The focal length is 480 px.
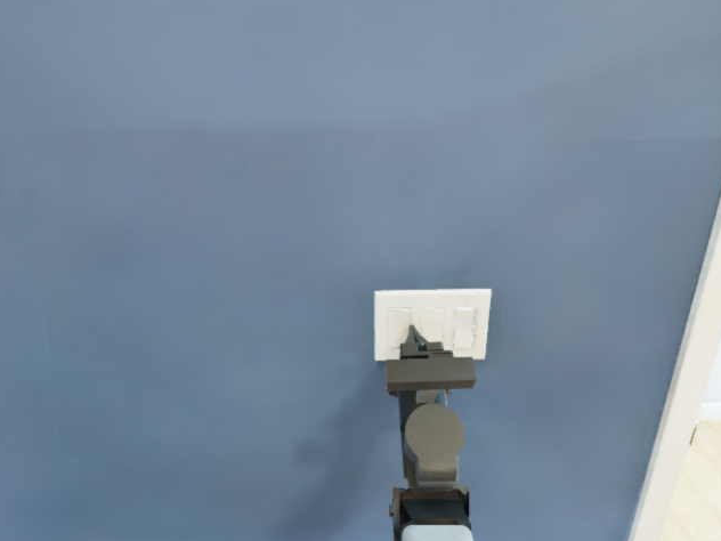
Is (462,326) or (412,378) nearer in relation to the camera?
(412,378)

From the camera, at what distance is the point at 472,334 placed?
0.684 m

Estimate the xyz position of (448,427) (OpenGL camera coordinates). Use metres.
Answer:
(0.085, -0.151, -0.459)

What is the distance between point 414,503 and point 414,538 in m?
0.057

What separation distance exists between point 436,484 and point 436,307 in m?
0.265

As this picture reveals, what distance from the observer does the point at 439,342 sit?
0.554m

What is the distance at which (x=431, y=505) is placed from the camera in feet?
1.617

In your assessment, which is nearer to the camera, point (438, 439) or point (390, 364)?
point (438, 439)

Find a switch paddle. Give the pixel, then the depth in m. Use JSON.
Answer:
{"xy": [466, 329], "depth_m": 0.680}

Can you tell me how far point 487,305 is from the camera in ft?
2.188

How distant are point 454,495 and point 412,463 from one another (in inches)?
2.90

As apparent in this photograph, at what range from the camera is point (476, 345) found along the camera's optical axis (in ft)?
2.272

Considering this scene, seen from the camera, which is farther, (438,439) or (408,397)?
(408,397)

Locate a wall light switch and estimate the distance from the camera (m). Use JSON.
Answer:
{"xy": [453, 299], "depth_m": 0.663}

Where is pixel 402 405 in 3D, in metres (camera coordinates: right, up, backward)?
(0.048, -0.157, -0.552)

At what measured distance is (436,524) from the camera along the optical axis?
0.468 m

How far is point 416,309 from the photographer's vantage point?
26.38 inches

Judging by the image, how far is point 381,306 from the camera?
2.191ft

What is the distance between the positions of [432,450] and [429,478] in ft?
0.082
